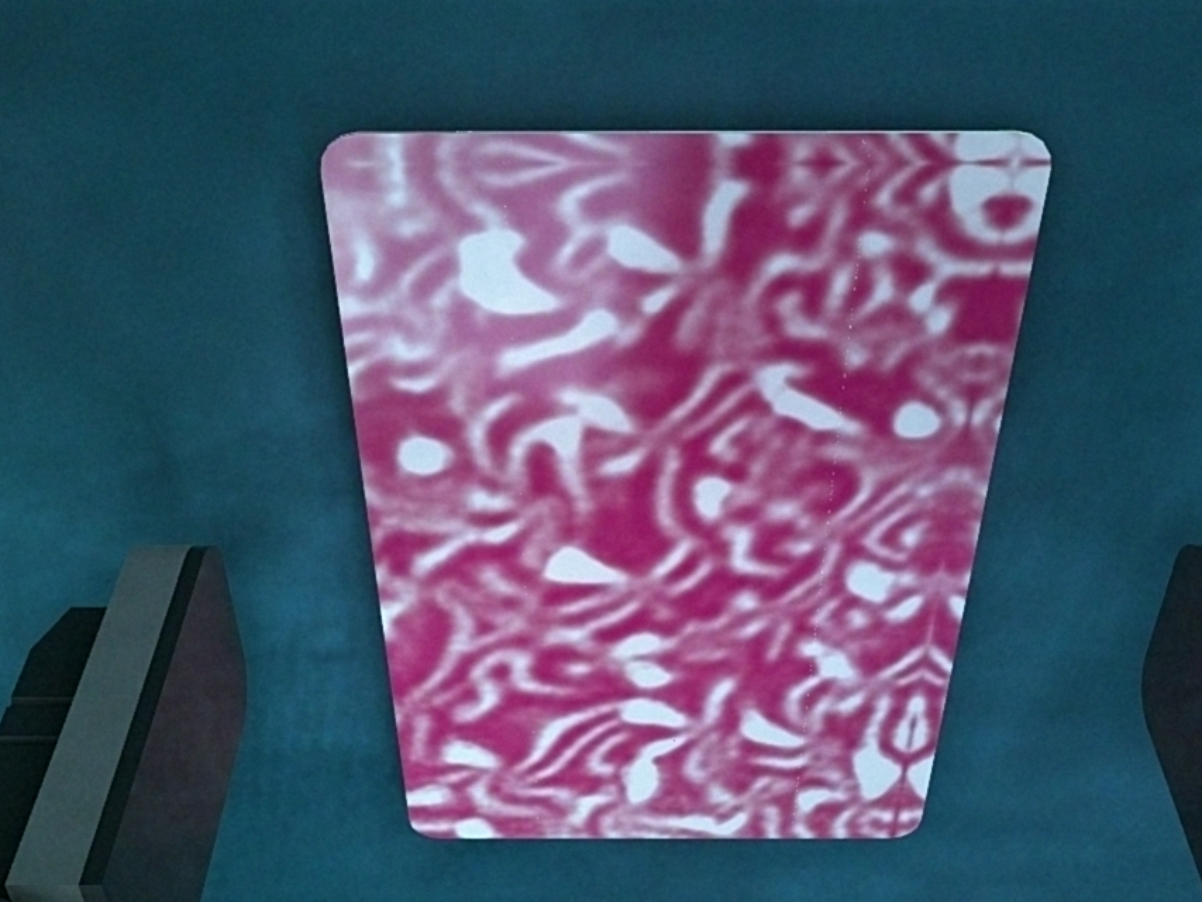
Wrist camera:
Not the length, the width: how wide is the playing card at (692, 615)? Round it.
That'd be about 6 cm.
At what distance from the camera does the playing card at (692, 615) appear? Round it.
Its depth is about 15 cm.
